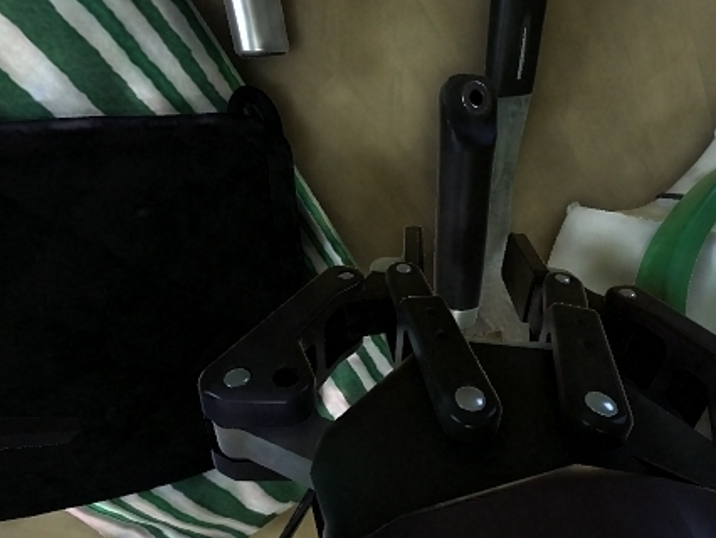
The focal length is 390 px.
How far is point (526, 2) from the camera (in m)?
0.171
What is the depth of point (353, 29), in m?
0.165
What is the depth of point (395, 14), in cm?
17.0
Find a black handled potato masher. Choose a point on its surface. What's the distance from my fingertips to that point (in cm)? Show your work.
Where the fingertips would meet: pixel (462, 248), depth ≈ 17.3 cm
Black handled potato masher: pixel (466, 98), depth ≈ 18.0 cm
Forward = object depth − fingertip depth = 18.0 − 17.3 = 0.7 cm
Right of the fingertips ≈ 0.3 cm
Down from the fingertips ≈ -6.9 cm
Straight-line distance = √(forward² + right² + down²) = √(0.7² + 0.3² + (-6.9)²) = 6.9 cm
